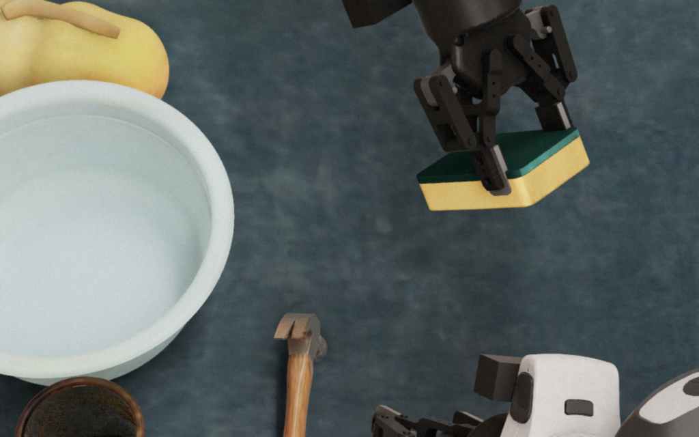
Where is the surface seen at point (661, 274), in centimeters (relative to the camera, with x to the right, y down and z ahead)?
(24.9, 4.5, 176.9)

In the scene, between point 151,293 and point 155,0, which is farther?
point 155,0

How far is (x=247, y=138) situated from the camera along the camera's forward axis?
6.127 feet

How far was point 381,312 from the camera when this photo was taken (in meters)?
1.772

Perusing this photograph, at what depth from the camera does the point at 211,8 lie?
1.941 m

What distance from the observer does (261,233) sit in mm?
1818

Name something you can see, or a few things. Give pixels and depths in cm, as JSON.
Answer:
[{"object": "mesh pen holder", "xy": [136, 412], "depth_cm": 162.9}]

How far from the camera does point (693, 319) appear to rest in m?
1.746

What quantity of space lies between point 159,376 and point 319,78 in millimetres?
306

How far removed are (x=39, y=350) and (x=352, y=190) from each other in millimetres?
288

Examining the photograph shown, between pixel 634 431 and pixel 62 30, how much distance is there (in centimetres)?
70.1

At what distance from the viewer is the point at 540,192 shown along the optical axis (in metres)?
1.590

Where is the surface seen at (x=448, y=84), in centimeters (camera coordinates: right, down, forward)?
(6.9, -9.4, 155.2)

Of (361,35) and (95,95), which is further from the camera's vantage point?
(361,35)

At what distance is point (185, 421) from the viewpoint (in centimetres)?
173.6

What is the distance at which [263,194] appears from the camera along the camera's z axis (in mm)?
1838

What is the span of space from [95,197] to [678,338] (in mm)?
493
